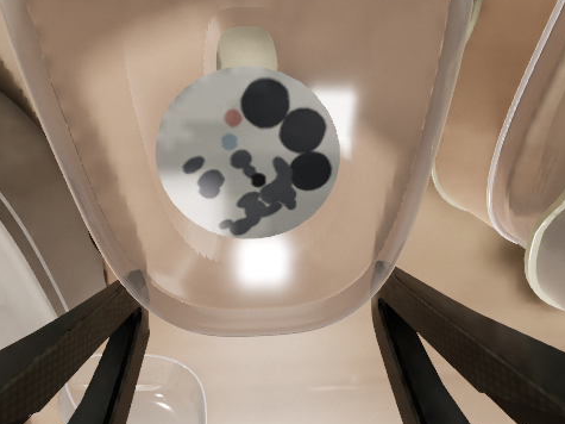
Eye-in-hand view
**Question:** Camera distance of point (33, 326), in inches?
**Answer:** Approximately 4.8 in

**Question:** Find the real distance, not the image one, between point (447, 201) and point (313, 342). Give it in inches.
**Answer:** Approximately 4.4 in

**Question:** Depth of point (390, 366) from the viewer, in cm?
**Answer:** Approximately 8.8 cm

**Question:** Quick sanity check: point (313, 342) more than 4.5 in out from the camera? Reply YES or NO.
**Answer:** YES

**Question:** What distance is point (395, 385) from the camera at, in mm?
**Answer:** Approximately 86 mm

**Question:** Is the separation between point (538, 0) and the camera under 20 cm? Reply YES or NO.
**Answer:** YES

